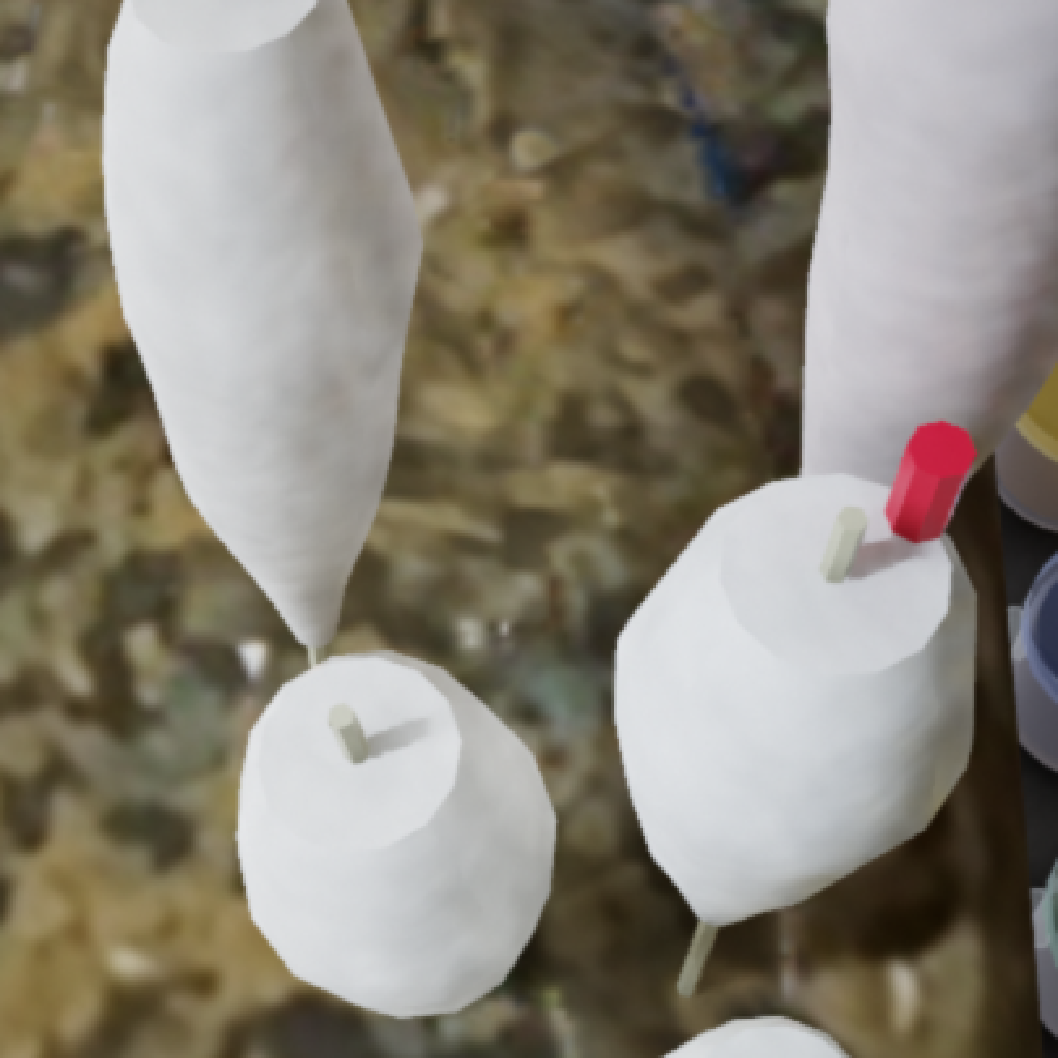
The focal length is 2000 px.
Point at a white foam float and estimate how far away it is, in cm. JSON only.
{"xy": [455, 881], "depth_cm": 11.7}
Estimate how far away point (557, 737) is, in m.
0.173
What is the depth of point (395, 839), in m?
0.113
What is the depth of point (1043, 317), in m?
0.102
